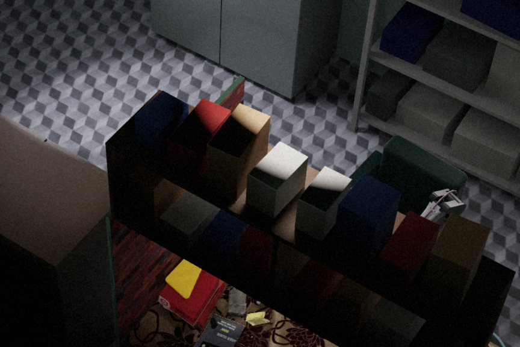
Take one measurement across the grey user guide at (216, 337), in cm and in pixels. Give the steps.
True size ≈ 12.5 cm
Edges: (204, 330), (232, 346)
Size in the image = √((232 - 204)² + (346 - 330)²) = 32 px
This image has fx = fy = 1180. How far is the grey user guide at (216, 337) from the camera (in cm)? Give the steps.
Distance from the camera = focal length · true size / size in the image = 1180 · 12.5 / 32 = 460.9 cm
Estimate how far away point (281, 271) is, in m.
3.503
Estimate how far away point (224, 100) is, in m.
4.152
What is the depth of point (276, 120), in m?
6.046
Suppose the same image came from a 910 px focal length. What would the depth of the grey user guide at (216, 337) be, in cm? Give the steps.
Distance from the camera = focal length · true size / size in the image = 910 · 12.5 / 32 = 355.5 cm
